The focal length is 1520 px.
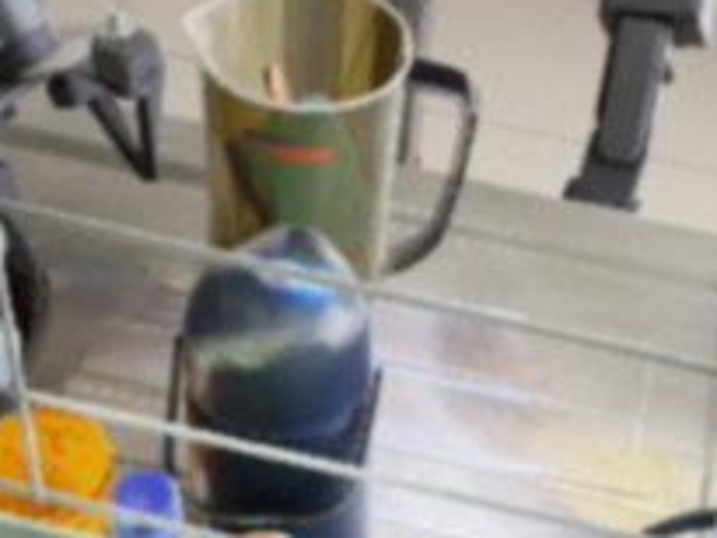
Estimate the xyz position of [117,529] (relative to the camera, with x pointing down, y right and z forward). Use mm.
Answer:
(117, -108, 691)

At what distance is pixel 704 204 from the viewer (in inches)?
102.44

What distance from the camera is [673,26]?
1508 mm

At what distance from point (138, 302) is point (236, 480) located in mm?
333

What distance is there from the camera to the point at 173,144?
4.167 feet

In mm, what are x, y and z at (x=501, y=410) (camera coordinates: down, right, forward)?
(102, 103, 1090)

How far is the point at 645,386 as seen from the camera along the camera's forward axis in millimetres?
1113

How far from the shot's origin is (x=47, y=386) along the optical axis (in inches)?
43.29

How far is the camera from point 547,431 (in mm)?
1078

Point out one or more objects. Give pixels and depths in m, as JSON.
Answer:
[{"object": "translucent jug", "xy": [257, 158], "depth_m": 0.988}]

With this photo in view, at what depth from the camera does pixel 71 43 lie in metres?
0.84

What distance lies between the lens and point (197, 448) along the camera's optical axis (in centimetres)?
86.0

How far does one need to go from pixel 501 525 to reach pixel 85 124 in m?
0.51
